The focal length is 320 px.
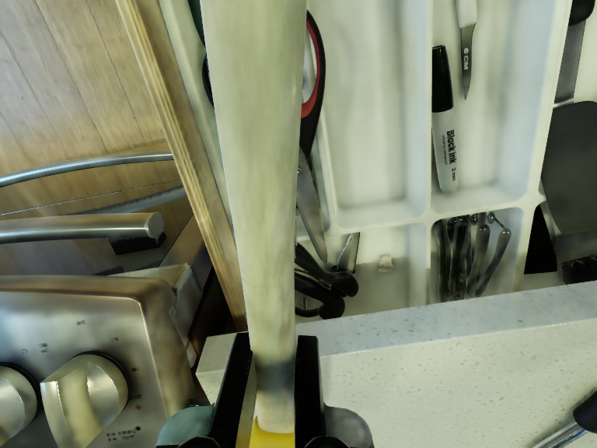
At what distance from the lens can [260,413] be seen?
0.394 ft

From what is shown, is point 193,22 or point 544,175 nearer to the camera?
point 193,22

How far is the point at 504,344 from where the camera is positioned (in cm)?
23.3

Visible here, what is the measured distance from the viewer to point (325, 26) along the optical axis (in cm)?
27.3

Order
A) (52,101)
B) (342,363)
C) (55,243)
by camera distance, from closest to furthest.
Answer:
(342,363), (55,243), (52,101)

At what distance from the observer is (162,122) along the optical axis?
227 millimetres

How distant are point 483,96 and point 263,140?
31.5cm

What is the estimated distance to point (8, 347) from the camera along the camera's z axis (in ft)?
0.760

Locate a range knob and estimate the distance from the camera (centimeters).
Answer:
(98, 379), 21.2 centimeters

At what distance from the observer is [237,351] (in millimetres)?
98

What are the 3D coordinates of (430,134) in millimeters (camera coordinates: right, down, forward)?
(112, -76, 273)

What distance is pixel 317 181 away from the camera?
331mm

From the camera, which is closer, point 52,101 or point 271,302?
point 271,302

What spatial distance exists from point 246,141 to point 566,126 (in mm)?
358

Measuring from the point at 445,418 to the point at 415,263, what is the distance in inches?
5.89

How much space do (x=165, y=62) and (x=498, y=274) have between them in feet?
1.283

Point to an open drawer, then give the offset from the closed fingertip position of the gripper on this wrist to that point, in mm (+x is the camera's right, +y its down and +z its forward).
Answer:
(151, 40), offset (-88, -166, 97)

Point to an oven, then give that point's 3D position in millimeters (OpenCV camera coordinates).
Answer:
(144,166), at (-363, -135, 757)

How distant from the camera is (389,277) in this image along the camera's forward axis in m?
0.394

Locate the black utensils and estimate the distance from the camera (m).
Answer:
[329,309], 0.362 m

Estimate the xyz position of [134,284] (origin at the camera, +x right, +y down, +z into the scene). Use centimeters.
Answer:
(-12.5, 4.6, 24.3)
